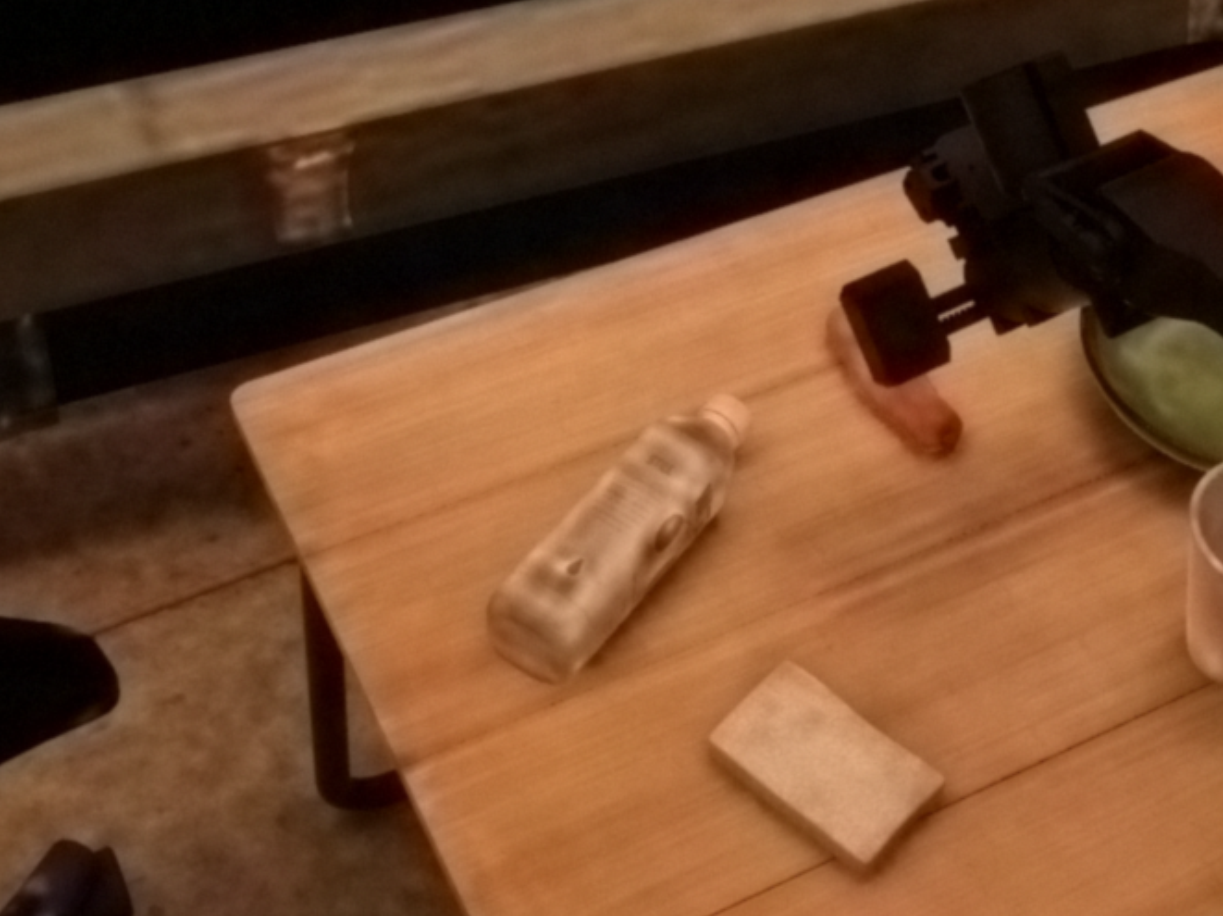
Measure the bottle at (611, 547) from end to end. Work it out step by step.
Physical size ≈ 19.5 cm
Opposite edges: (507, 662), (726, 421)
Size in the image = √((726 - 507)² + (662 - 421)²) = 326 px
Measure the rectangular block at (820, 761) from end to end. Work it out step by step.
Physical size ≈ 11.7 cm
Opposite edges: (742, 699), (906, 830)
Size in the image = √((906 - 742)² + (830 - 699)²) = 210 px
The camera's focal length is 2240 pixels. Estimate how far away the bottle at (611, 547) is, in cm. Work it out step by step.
Depth = focal length × physical size / size in the image = 2240 × 19.5 / 326 = 134.0 cm
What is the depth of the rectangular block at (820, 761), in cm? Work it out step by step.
Depth = focal length × physical size / size in the image = 2240 × 11.7 / 210 = 124.8 cm
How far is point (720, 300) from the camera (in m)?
1.479
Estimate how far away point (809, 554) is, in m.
1.341
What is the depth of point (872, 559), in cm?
134.4
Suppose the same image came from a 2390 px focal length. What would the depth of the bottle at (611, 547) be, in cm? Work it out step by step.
Depth = focal length × physical size / size in the image = 2390 × 19.5 / 326 = 143.0 cm
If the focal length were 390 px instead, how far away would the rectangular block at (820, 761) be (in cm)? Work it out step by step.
Depth = focal length × physical size / size in the image = 390 × 11.7 / 210 = 21.7 cm
